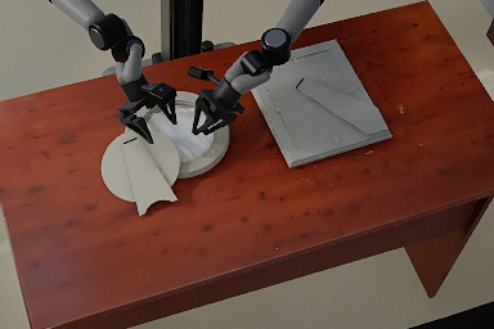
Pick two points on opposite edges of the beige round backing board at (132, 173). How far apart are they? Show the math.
Real size ≈ 17.2 cm
Edges: (107, 185), (178, 154)
Size in pixels = √((178 − 107)² + (185 − 154)²) = 77 px
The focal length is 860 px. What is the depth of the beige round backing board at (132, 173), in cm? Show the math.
Distance from the camera = focal length × real size ÷ size in pixels = 860 × 17.2 ÷ 77 = 192.1 cm
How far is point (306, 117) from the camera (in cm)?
201.8
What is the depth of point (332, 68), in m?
2.109
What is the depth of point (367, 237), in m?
2.128
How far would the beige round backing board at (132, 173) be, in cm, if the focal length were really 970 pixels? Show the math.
Distance from the camera = focal length × real size ÷ size in pixels = 970 × 17.2 ÷ 77 = 216.7 cm
